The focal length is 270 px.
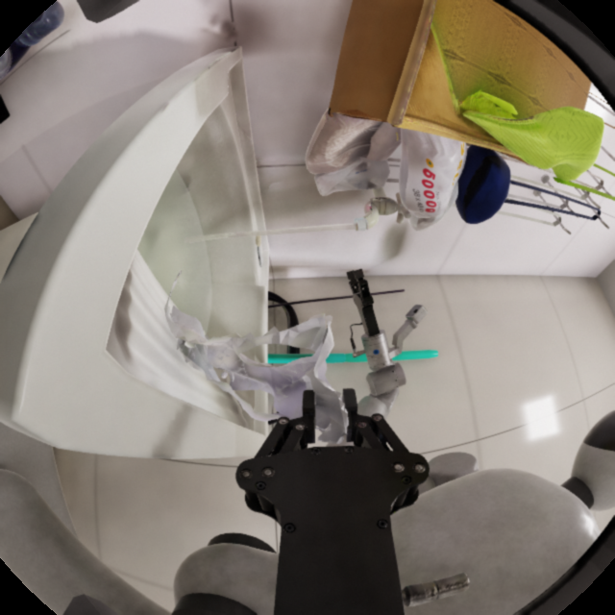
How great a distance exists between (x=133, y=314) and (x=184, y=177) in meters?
0.344

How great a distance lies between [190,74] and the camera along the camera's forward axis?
175mm

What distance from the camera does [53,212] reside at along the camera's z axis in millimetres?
80

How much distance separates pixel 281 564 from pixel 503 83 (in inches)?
15.91

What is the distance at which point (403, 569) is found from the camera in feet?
0.527

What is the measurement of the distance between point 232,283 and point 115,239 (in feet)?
1.786

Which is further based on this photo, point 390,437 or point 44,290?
point 390,437

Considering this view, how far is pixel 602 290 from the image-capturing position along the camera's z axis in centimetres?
90.0

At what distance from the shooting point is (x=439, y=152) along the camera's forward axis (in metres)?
0.321

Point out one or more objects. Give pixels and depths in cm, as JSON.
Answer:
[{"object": "white cloth", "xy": [234, 362], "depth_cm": 24.6}, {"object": "water tap", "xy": [383, 204], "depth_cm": 46.9}, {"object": "navy blue bag", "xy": [482, 184], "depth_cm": 35.9}, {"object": "plastic bag", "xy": [365, 177], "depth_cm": 45.0}, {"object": "green cloth", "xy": [564, 151], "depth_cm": 14.3}]

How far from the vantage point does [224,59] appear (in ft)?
0.759

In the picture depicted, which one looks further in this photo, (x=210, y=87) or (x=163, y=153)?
(x=210, y=87)

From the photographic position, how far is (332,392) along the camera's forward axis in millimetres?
153

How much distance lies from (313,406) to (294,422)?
0.015m

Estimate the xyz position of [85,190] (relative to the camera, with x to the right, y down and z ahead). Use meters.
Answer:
(-0.099, -0.052, 0.085)

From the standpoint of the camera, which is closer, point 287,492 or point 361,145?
point 287,492

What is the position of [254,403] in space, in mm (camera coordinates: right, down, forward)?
(-110, 198, 534)

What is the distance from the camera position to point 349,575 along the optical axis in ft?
0.201
